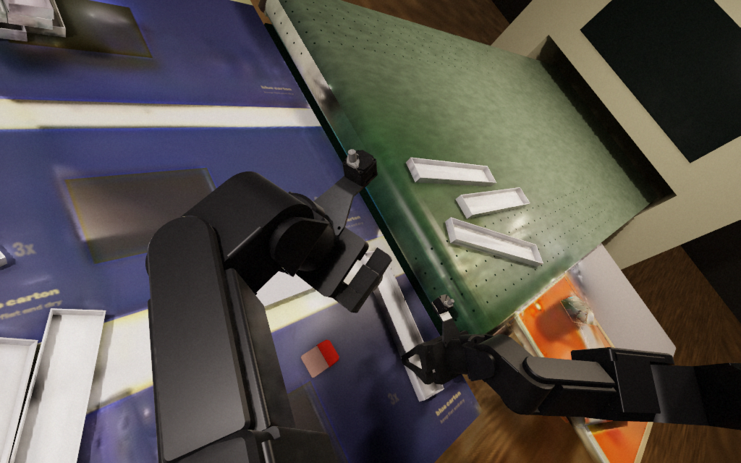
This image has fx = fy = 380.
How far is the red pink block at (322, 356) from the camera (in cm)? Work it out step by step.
Actual span ≈ 5.6 cm
Edge pixels: (306, 367), (334, 348)
Span in pixels = √((334 − 306)² + (367 − 348)²) = 34 px
Depth = focal length × actual span ÷ span in pixels = 380 × 5.6 ÷ 34 = 62.6 cm
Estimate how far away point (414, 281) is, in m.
0.84
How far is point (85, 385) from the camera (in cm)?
44.4
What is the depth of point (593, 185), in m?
1.52
